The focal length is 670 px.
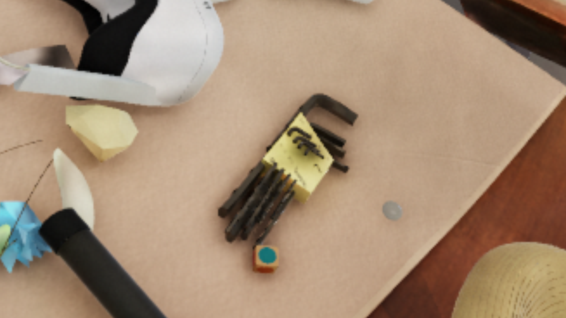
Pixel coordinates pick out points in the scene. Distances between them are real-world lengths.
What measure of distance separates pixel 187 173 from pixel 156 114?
6.6cm

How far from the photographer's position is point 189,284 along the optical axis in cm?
50.7

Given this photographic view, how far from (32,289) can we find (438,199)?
35.1 centimetres

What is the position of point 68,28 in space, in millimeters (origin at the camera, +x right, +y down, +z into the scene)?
(-192, -119, 630)

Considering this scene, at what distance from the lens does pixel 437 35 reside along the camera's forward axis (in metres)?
0.780

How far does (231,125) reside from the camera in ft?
2.004

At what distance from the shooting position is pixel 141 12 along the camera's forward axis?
0.527 m

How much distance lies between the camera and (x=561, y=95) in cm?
77.5

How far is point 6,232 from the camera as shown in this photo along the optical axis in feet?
1.456

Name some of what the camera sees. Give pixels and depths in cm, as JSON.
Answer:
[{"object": "black long rod", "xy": [111, 287], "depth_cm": 44.3}, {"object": "vr headset", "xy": [151, 63], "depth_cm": 52.8}]

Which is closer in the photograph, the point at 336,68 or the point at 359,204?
the point at 359,204

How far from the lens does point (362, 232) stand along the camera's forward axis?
22.67 inches

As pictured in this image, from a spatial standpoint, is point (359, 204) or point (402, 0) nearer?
point (359, 204)

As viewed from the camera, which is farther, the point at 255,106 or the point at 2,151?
the point at 255,106

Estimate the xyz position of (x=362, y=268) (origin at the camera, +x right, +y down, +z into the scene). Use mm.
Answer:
(67, 91, 553)

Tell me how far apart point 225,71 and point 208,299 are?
23.8cm

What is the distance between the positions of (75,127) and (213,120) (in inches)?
5.09

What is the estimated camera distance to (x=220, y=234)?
0.539m
